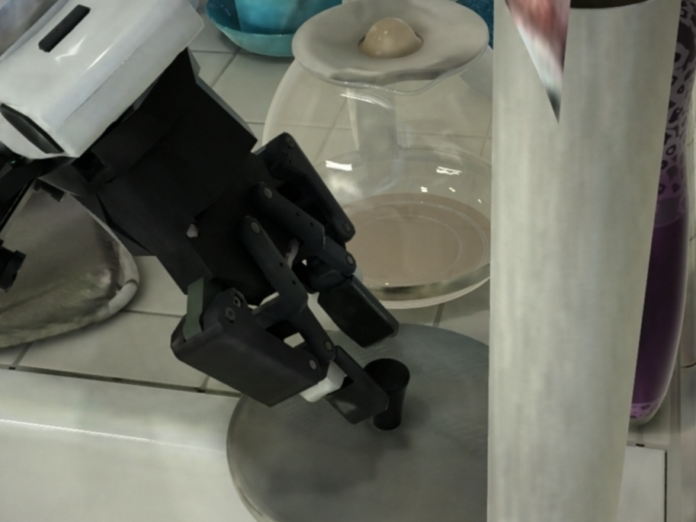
What's the z-distance of the spot at (191, 310) from the camera?
41.5cm.

How far is the spot at (25, 414) from me, looking through this camera?
56.4cm.

I'm wondering how far the spot at (184, 408) is from the spot at (166, 52).
25.2cm.

What's the z-distance of the spot at (609, 68) from the camera?
25.1cm.

